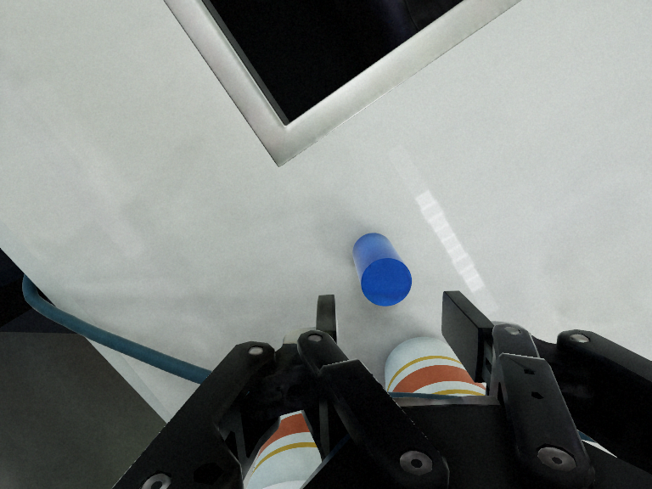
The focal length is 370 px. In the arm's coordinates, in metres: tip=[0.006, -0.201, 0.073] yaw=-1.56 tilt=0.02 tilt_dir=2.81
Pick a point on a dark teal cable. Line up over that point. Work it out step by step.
Dark teal cable: pixel (170, 366)
Going straight down, the gripper lands at: (374, 275)
Offset right in the image ≈ -0.117 m
Offset up in the image ≈ -0.043 m
Image right, in the arm's axes = (cos(yaw), sin(yaw)) = (cos(-1.56), sin(-1.56)) = (0.011, -1.000)
Image up, in the arm's axes = (-sin(yaw), cos(yaw)) = (1.000, 0.011)
Move = offset right × image right + offset up × image up = -0.117 × (0.011, -1.000) + (-0.043) × (1.000, 0.011) = (-0.044, 0.117) m
Goal = tip + move = (0.006, -0.201) + (-0.044, 0.117) = (-0.038, -0.084) m
Length of the move = √((-0.044)² + 0.117²) = 0.125 m
Lined up before moving (within 0.02 m)? 0.125 ≥ 0.02, so no
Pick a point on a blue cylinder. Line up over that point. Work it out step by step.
Blue cylinder: pixel (379, 267)
Going straight down, the gripper lands at: (374, 275)
Offset right in the image ≈ 0.002 m
Offset up in the image ≈ 0.005 m
Image right, in the arm's axes = (cos(yaw), sin(yaw)) = (cos(-1.56), sin(-1.56)) = (0.011, -1.000)
Image up, in the arm's axes = (-sin(yaw), cos(yaw)) = (1.000, 0.011)
Move = offset right × image right + offset up × image up = 0.002 × (0.011, -1.000) + 0.005 × (1.000, 0.011) = (0.005, -0.002) m
Goal = tip + move = (0.006, -0.201) + (0.005, -0.002) = (0.011, -0.203) m
Length of the move = √(0.005² + (-0.002)²) = 0.005 m
Lined up before moving (within 0.02 m)? 0.005 < 0.02, so yes
